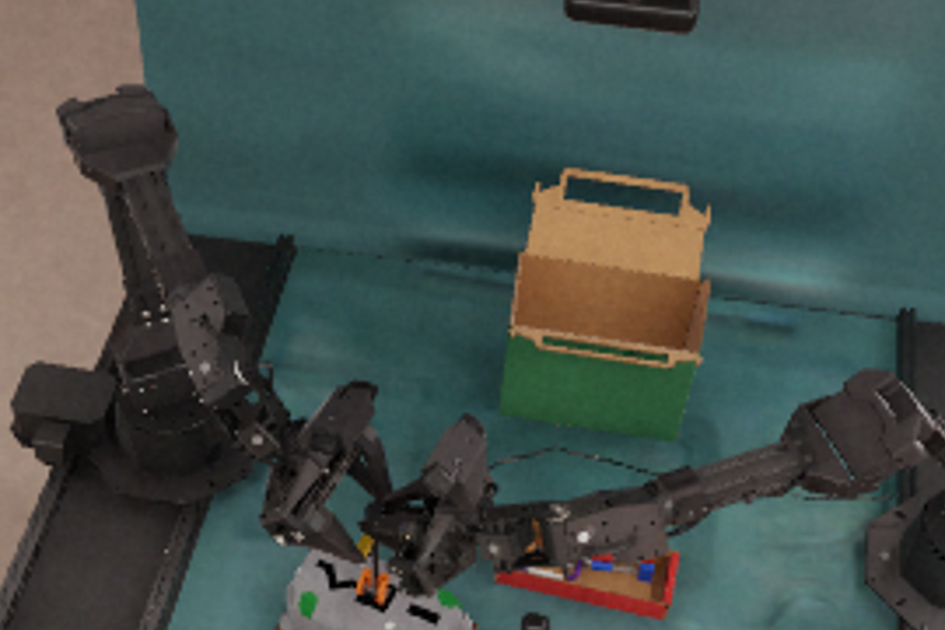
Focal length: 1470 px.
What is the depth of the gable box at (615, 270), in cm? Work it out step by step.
Real span ≈ 31.2 cm
Edge pixels: (592, 430), (629, 175)
Span in pixels = √((629 − 592)² + (430 − 175)²) = 258 px
Depth = focal length × real span / span in pixels = 1470 × 31.2 / 258 = 177.8 cm
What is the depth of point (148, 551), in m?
1.716
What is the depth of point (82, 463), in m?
1.788
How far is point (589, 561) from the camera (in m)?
1.707
